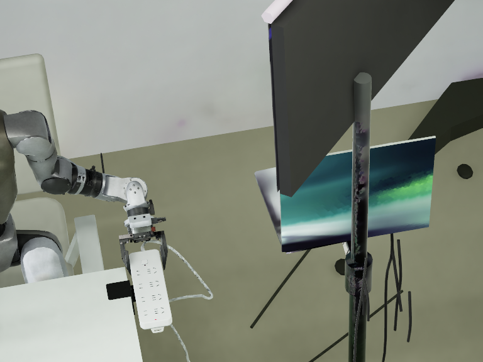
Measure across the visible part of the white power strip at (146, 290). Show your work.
Real size ≈ 6.8 cm
Edges: (134, 292), (165, 287)
Apparent size = √((165 − 134)² + (292 − 287)²) = 31 px
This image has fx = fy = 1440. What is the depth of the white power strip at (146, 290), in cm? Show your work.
Distance = focal length × real size / apparent size = 1440 × 6.8 / 31 = 315.9 cm
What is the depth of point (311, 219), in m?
2.967
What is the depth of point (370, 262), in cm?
299.3
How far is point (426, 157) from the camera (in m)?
2.905
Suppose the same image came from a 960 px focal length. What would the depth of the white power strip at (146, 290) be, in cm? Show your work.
Distance = focal length × real size / apparent size = 960 × 6.8 / 31 = 210.6 cm
